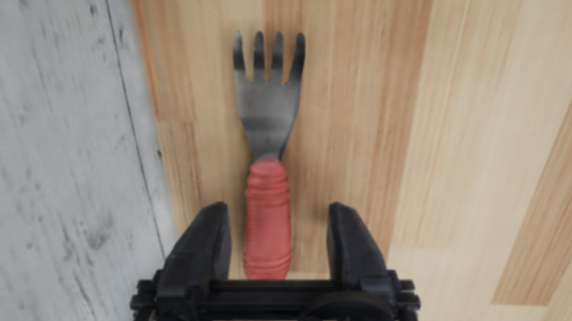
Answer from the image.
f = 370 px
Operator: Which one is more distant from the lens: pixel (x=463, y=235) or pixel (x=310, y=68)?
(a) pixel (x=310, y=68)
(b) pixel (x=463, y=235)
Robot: b
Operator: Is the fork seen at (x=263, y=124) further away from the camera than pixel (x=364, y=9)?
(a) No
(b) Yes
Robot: b
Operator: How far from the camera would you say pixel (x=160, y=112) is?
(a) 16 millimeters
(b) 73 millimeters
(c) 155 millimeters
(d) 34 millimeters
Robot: c
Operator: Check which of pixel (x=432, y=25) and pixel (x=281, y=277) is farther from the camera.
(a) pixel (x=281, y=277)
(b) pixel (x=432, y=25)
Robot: a
